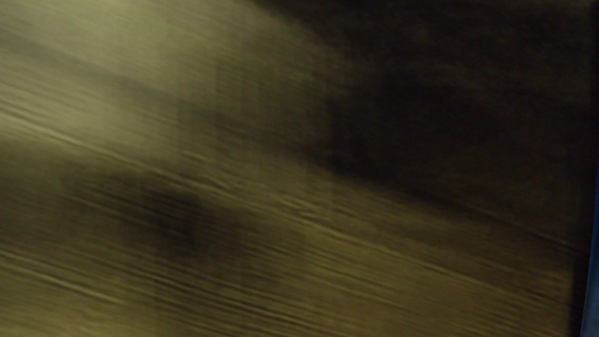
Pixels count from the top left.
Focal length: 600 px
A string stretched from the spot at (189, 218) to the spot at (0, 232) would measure 0.05 m.
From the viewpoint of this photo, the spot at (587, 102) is 0.19 m away.
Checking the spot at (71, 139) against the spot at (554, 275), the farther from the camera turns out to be the spot at (554, 275).
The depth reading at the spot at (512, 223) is 0.19 m.
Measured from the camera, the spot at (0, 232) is 0.16 m away.
